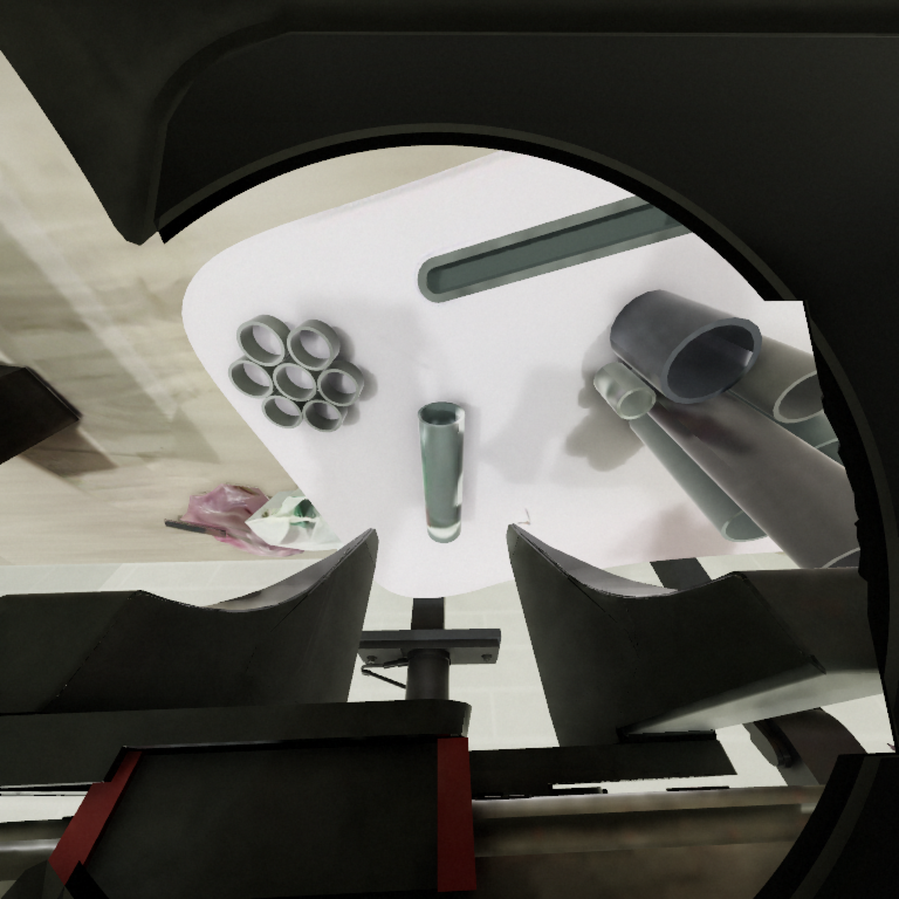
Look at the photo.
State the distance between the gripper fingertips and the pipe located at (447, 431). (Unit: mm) 66 mm
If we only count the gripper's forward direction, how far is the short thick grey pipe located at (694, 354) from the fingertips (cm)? 6.9 cm
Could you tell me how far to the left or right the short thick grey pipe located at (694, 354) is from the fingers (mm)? right: 141 mm
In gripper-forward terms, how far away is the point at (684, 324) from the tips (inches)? 1.9 in
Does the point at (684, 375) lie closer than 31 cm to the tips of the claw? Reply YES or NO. YES
